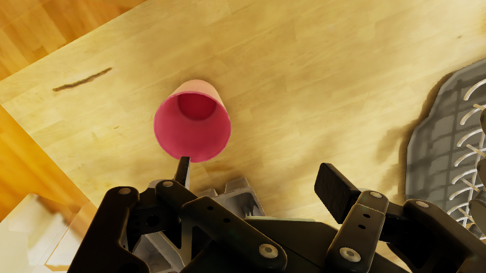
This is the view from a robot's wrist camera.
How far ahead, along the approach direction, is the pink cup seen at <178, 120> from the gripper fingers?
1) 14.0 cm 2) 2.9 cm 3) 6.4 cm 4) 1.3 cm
1
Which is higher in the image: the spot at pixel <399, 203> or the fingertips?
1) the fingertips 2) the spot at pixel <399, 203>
1
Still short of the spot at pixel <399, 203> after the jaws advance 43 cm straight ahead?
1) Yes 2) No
2
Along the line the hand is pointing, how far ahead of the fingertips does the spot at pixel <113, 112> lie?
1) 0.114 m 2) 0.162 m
2
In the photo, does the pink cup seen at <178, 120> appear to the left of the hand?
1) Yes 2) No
1
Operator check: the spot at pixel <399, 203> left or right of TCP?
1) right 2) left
1
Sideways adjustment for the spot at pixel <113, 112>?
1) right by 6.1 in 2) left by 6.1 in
2
